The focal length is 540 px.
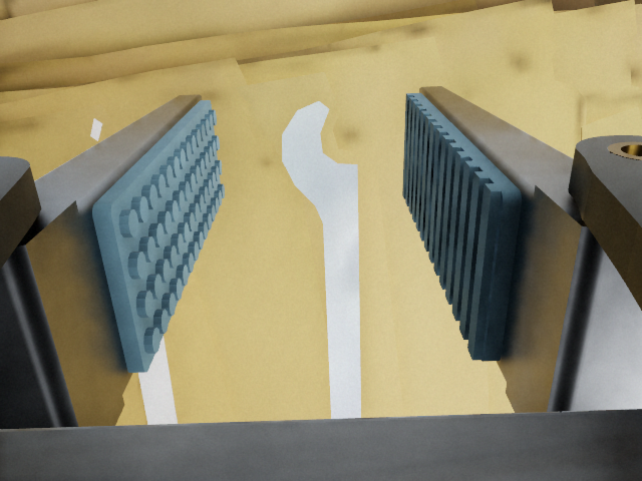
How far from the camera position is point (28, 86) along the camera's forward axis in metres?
0.17

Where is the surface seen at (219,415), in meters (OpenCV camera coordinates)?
(-0.039, 0.067, 0.205)

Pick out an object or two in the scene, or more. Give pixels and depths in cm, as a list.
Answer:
- white strip (342, 288): 18.2 cm

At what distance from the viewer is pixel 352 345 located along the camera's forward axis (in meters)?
0.19

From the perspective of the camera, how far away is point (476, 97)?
0.16 metres

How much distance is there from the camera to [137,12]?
15.9cm

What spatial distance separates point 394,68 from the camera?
156 mm

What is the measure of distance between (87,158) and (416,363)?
155 mm

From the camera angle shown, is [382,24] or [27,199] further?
[382,24]

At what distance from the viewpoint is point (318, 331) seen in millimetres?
191

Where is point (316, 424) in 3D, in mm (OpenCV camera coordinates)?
(0, 8, 25)

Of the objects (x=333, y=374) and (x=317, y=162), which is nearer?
(x=317, y=162)

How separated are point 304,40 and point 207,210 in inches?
3.09

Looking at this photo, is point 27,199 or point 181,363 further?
point 181,363

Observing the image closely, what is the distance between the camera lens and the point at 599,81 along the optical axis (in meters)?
0.16

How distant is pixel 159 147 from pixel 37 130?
10.7 centimetres

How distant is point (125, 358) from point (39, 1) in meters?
0.14

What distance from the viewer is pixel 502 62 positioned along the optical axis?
15.4 centimetres
